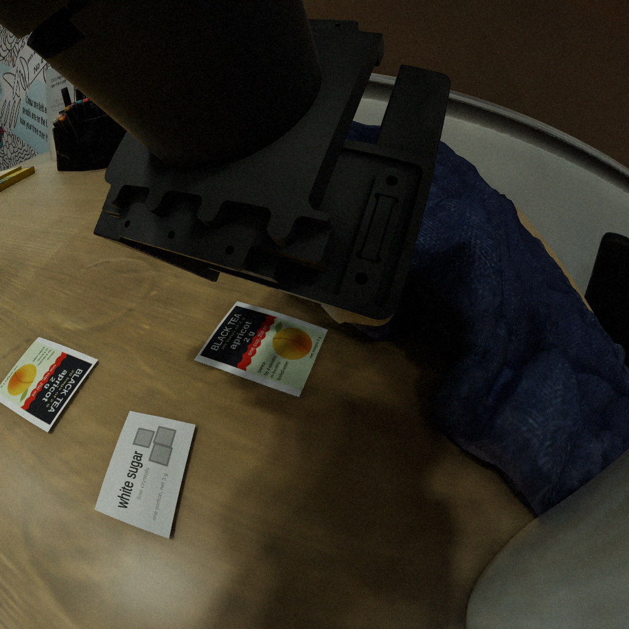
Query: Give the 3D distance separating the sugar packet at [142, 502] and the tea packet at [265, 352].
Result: 0.106 m
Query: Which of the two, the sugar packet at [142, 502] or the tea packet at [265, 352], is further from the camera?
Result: The tea packet
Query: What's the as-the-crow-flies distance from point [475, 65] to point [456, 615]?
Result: 0.746 m
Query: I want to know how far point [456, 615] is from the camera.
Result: 0.079 m
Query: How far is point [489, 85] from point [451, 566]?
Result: 0.717 m
